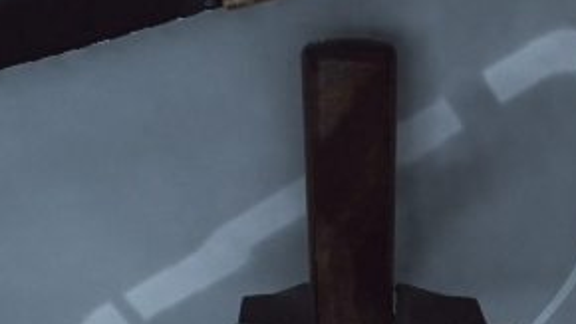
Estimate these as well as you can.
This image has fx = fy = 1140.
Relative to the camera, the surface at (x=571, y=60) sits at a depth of 21.5 cm.
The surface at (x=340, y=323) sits 22.5 cm from the camera.
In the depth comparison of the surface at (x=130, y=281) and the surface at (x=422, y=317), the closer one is the surface at (x=422, y=317).
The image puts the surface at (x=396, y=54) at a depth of 20.8 cm.
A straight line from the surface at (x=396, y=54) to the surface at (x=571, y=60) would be 3.5 cm long.
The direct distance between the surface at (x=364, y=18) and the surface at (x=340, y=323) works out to 6.0 cm.
